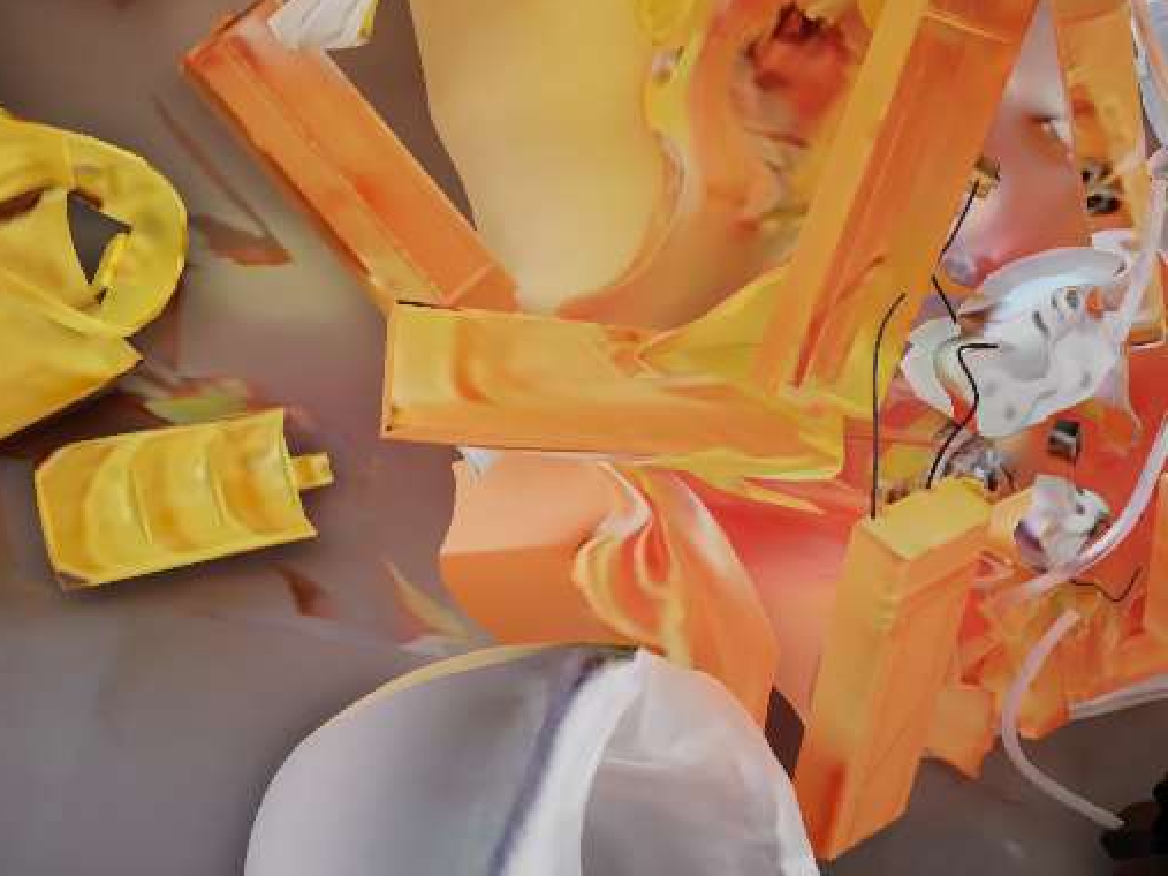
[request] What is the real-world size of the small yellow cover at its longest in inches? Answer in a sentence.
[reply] End to end, the small yellow cover spans about 2.9 inches.
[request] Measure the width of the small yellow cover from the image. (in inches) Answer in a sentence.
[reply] The small yellow cover has a width of 1.3 inches.
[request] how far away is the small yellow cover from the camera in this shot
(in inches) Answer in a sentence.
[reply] Measured from the camera, the small yellow cover is 15.7 inches away.
